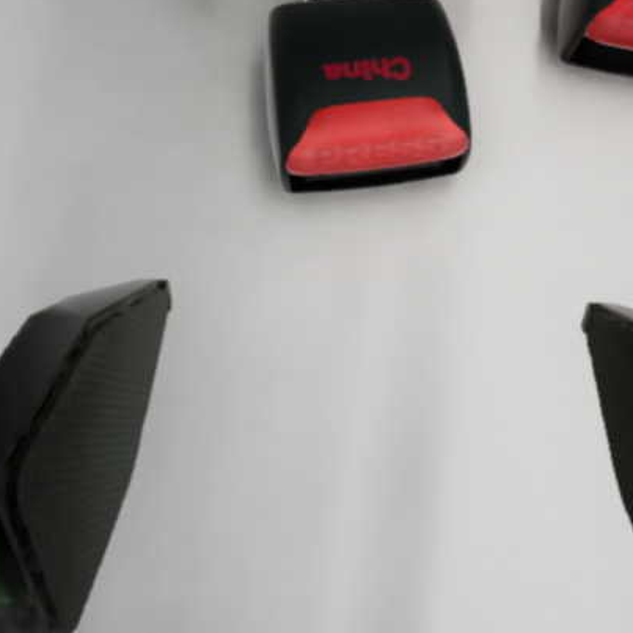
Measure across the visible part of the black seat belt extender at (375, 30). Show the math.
Physical span ~ 4.6 cm
Edge pixels: (267, 42), (448, 22)
Span in pixels = sqrt((448 - 267)**2 + (42 - 22)**2) = 182 px
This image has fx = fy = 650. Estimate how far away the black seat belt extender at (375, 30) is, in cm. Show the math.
Distance from the camera = focal length * physical span / span in pixels = 650 * 4.6 / 182 = 16.4 cm
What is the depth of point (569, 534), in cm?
16.9
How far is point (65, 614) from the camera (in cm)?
7.0
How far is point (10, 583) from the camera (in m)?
0.064
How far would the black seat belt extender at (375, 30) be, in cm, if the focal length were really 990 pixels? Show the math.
Distance from the camera = focal length * physical span / span in pixels = 990 * 4.6 / 182 = 25.0 cm
